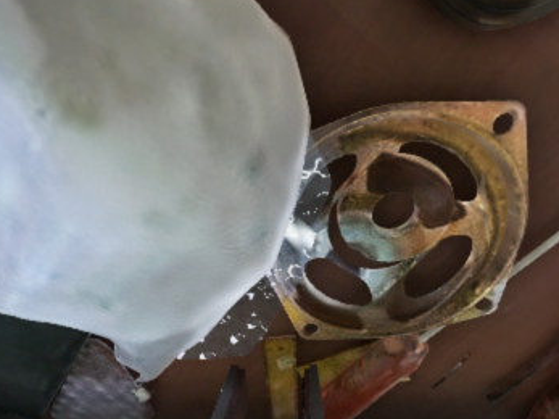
the yellow-gold strip lateral displacement from the gripper axis:
0.004 metres to the right
jaw tips to the spot at pixel x=281, y=353 forward along the gripper's pointing direction:
0.007 metres
the yellow scrap at x=335, y=365 left/right of gripper:
Right
left-right and up-down from the gripper's centerline to the spot at pixel x=281, y=353:
0.003 metres to the right, 0.010 metres up
